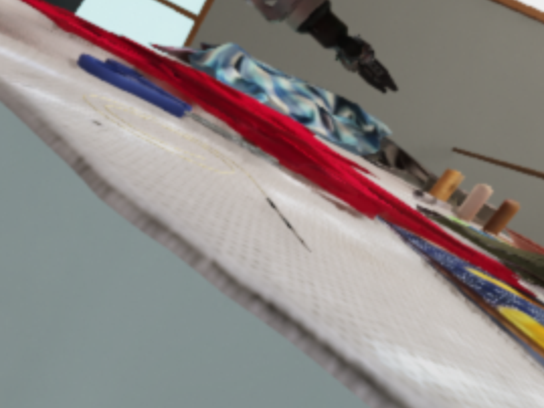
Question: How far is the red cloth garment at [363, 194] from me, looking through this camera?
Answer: 296 millimeters

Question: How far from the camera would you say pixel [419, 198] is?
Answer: 667 millimeters

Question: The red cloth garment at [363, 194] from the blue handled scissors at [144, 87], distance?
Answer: 142 millimeters

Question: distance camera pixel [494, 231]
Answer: 742 millimeters

